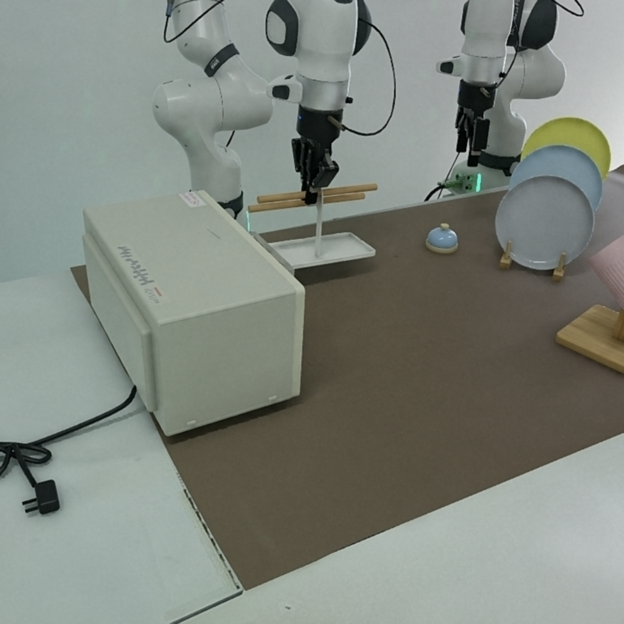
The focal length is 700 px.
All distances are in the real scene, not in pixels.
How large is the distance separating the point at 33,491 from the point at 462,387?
2.044 feet

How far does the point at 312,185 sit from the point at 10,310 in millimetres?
561

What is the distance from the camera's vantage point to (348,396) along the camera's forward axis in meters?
1.051

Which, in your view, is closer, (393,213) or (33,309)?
(33,309)

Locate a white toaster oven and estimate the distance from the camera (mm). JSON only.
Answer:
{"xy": [231, 332], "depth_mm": 895}

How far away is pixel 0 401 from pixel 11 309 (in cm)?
25.2

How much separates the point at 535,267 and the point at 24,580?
106.0 cm

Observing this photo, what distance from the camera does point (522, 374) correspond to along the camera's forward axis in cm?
112.1

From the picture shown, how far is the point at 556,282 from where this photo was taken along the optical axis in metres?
1.386

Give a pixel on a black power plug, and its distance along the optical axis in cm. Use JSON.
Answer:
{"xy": [47, 491], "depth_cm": 84.2}

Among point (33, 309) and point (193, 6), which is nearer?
point (33, 309)

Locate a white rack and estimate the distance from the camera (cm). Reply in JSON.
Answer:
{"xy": [341, 249], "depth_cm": 136.1}

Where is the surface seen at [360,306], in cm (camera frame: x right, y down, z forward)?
(8.7, -1.0, 127.0)

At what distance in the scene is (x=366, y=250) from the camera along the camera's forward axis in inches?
53.61

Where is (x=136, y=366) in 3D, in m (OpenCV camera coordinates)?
(-0.232, 0.073, 0.933)

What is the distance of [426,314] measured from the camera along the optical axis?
1260 millimetres

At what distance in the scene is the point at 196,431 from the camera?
96.8 cm

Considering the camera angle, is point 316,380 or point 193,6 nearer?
point 316,380

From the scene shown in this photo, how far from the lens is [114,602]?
2.434 ft

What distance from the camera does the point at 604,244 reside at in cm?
154.5

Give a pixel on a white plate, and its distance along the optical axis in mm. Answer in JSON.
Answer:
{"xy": [533, 224], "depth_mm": 1400}
